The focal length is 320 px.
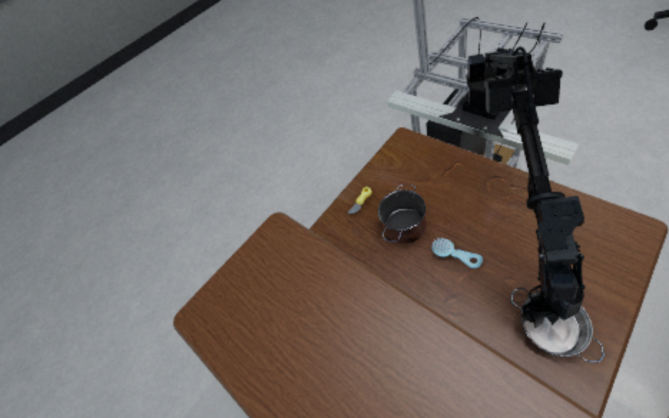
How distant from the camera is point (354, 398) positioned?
42.6 centimetres

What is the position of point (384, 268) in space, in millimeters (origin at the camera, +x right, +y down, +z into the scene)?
(103, 121, 647)

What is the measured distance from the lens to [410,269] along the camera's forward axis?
62.9 cm

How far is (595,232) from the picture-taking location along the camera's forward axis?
557 millimetres

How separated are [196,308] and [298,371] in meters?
0.218

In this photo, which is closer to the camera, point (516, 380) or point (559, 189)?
point (516, 380)

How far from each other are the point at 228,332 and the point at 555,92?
24.56 inches

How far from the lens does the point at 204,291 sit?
1.936ft

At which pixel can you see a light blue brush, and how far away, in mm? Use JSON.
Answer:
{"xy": [439, 249], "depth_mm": 621}

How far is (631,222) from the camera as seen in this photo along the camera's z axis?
0.546 meters

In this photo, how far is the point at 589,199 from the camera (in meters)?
0.593

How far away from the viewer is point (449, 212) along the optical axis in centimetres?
67.2

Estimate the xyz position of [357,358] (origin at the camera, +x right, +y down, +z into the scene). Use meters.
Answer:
(0.034, 0.209, 0.452)

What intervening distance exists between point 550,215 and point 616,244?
0.290m

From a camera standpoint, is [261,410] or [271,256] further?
[271,256]

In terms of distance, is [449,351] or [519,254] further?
[519,254]

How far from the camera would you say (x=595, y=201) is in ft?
1.929

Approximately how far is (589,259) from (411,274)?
323mm
